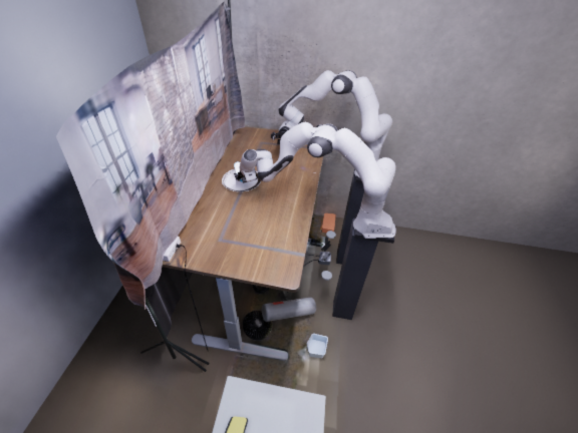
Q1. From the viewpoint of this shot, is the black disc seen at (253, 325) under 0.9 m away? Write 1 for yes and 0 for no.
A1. 0

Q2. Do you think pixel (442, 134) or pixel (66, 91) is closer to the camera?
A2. pixel (66, 91)

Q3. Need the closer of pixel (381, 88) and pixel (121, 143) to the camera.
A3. pixel (121, 143)

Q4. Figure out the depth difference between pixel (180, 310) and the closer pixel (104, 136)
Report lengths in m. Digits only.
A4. 1.3

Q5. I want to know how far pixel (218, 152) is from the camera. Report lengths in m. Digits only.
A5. 2.1

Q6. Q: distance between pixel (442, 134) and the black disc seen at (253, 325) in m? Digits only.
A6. 1.9

